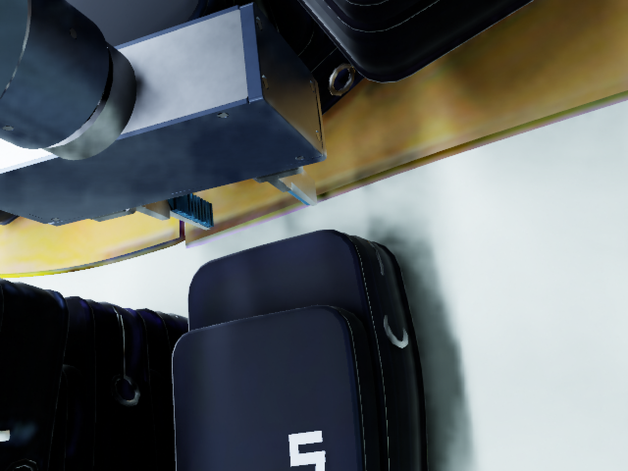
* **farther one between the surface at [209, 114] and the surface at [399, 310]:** the surface at [399, 310]
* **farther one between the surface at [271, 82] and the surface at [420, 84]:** the surface at [420, 84]
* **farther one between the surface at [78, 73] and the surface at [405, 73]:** the surface at [405, 73]
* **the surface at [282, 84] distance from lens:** 11 in
